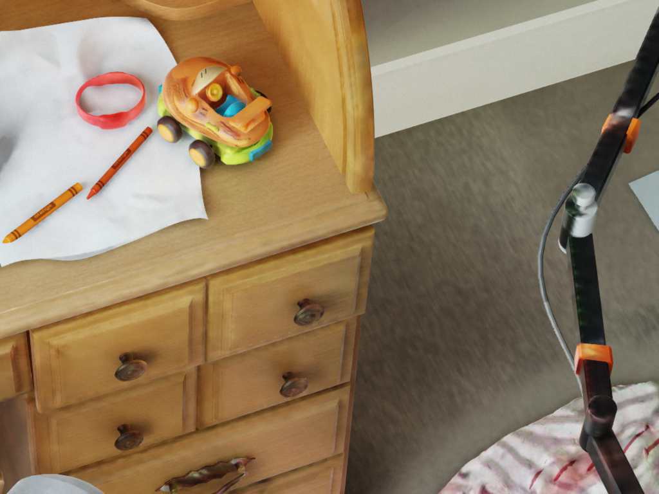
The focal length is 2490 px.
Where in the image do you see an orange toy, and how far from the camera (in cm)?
(190, 106), 238.7 cm

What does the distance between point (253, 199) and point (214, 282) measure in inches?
3.46

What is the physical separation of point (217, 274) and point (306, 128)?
6.97 inches

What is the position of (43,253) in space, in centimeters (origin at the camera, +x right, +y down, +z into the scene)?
(-26.9, 0.6, 234.6)

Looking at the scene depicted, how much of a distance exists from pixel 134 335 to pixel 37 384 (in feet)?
0.36

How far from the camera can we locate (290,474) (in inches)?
110.14

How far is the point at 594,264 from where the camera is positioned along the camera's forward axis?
1.95 metres

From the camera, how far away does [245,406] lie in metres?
2.62

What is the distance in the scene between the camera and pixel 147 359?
2.44 m

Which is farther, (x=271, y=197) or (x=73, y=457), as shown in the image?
(x=73, y=457)

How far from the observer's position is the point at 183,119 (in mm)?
2403

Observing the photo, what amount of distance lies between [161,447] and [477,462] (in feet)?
1.83

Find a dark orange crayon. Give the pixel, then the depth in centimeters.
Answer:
[99,183], 239.0 centimeters

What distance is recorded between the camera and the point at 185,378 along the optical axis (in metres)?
2.54

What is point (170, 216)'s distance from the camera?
2379 mm

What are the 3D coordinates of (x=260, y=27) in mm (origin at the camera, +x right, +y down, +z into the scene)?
(-69, -222, 2523)

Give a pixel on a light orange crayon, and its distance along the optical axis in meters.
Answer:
(17,233), 2.353 meters

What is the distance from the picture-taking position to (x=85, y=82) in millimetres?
2451

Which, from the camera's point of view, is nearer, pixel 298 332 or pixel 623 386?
pixel 298 332

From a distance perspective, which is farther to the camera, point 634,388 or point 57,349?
point 634,388
